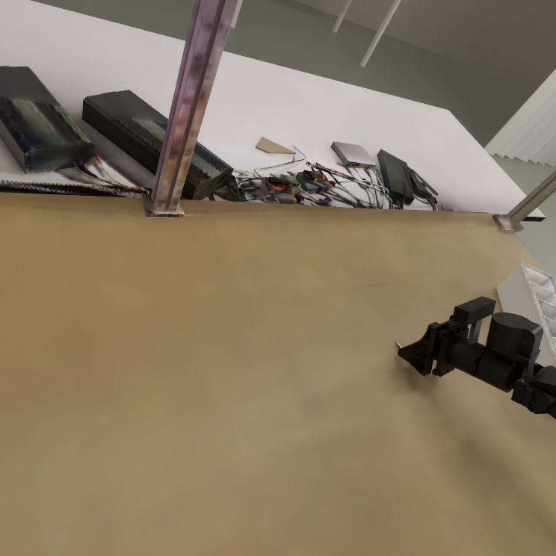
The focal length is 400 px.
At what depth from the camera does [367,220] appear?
1052 mm

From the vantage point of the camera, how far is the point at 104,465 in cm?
49.4

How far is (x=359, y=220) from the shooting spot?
103.9 centimetres

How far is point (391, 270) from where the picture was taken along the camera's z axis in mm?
965

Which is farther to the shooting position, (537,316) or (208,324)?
(537,316)

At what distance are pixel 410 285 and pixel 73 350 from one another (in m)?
0.72

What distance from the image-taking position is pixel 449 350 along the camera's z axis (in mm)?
690

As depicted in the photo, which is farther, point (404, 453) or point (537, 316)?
point (537, 316)

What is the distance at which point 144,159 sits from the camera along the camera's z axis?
0.86 m

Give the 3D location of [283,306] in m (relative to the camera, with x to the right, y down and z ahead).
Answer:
(0.012, 0.055, 0.759)

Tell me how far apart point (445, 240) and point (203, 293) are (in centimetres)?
77.3

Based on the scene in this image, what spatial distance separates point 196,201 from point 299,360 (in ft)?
1.27

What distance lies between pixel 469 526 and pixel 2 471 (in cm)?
66.2

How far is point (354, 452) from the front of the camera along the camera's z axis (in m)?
0.63

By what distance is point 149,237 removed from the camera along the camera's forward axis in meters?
0.74

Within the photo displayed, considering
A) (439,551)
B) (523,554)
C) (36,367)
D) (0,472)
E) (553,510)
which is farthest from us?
(553,510)

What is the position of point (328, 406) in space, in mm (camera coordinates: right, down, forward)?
(85, 214, 665)
